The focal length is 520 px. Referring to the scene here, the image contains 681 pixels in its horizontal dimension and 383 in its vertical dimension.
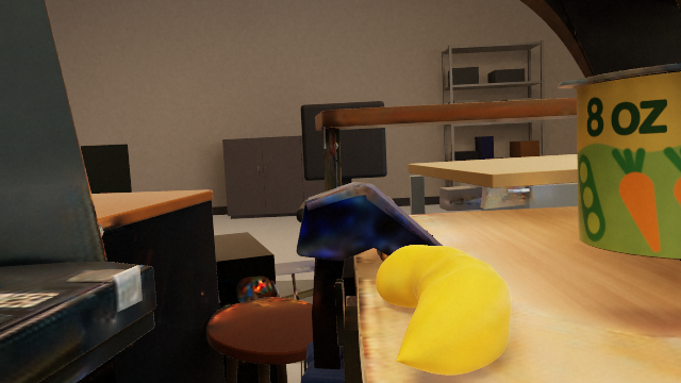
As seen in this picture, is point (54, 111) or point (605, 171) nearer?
point (605, 171)

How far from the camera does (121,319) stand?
0.477 metres

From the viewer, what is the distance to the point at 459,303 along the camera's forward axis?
0.471ft

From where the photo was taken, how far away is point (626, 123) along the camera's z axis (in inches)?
6.27

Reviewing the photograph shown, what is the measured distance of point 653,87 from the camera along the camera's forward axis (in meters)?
0.152

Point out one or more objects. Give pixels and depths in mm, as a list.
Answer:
- stool (233, 332): 1044 mm
- yellow banana (436, 282): 160 mm

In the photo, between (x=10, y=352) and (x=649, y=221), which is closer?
(x=649, y=221)

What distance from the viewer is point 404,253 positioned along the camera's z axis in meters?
0.204

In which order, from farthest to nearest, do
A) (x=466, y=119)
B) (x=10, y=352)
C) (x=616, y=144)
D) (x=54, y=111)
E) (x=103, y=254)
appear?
(x=103, y=254) > (x=54, y=111) > (x=466, y=119) > (x=10, y=352) > (x=616, y=144)

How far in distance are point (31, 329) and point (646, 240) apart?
384 mm

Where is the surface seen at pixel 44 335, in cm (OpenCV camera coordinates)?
(-21.5, 10.5, 38.1)

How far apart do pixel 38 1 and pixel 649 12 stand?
0.495 m

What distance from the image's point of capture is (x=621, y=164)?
6.36 inches

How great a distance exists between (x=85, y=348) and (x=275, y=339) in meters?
0.593

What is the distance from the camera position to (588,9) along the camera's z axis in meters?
0.208

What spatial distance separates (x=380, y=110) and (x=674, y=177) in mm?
309

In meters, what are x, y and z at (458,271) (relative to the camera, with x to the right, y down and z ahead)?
(0.035, 0.024, 0.157)

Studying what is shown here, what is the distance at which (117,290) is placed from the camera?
47.0 cm
